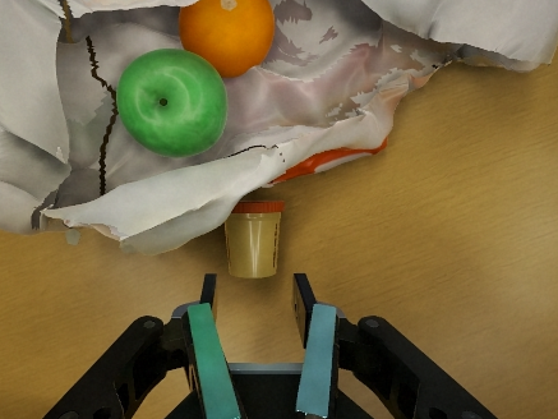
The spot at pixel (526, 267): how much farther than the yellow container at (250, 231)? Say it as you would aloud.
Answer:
sixty-five millimetres
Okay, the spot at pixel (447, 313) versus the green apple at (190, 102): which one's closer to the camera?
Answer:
the green apple at (190, 102)
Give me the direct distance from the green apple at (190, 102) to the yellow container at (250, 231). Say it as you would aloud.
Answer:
ninety-seven millimetres
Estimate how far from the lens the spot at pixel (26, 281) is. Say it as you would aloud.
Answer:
two hundred sixty-nine millimetres
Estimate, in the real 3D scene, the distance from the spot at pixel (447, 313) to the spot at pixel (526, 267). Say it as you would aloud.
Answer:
seventy-seven millimetres
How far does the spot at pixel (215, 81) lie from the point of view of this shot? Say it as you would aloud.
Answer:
two hundred thirty-three millimetres
